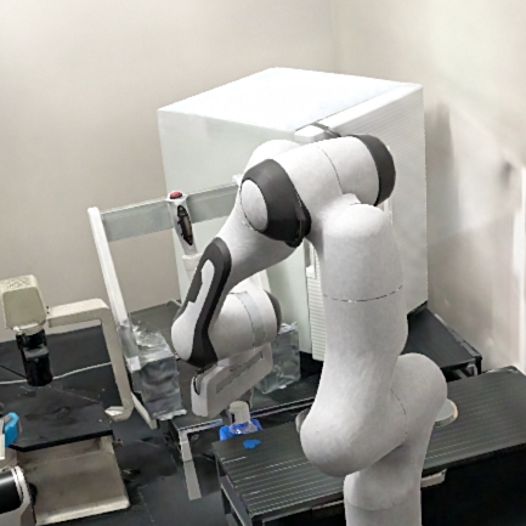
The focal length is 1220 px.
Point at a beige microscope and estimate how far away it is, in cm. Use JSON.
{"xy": [67, 475], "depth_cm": 220.3}
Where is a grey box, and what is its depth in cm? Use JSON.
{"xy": [159, 390], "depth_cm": 218.4}
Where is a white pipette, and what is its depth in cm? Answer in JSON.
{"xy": [185, 239], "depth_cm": 210.6}
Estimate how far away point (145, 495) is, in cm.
227.5
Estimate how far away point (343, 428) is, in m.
1.604
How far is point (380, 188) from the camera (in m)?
1.621
